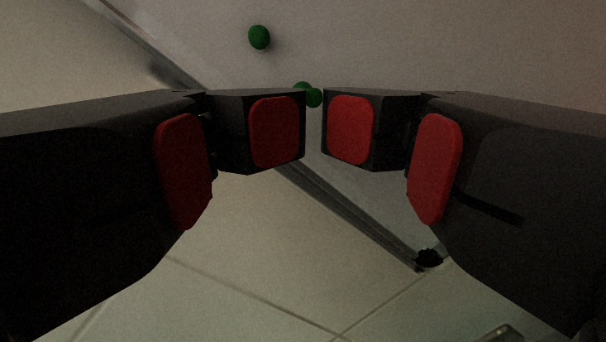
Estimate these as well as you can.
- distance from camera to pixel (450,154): 6.3 cm
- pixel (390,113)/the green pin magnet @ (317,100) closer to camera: Pixel (390,113)
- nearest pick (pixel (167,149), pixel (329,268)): Pixel (167,149)
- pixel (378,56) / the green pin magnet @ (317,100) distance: 8.3 cm
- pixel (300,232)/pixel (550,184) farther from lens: Pixel (300,232)
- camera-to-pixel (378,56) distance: 17.9 cm
